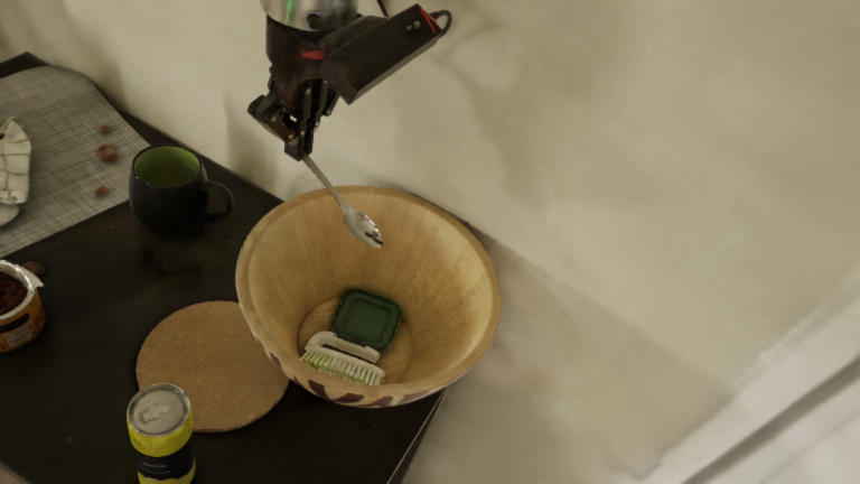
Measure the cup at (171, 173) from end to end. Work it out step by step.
Actual size ≈ 12.6 cm
Endpoints: (160, 143), (192, 230)
Apparent size = √((192 - 160)² + (230 - 143)²) = 93 px
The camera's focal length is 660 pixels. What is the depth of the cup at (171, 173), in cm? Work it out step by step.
Depth = focal length · actual size / apparent size = 660 · 12.6 / 93 = 89.4 cm
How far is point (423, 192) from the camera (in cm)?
87.2
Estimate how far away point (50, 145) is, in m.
0.992
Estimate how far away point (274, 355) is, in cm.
66.8
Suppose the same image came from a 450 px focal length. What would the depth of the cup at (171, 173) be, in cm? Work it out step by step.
Depth = focal length · actual size / apparent size = 450 · 12.6 / 93 = 61.0 cm
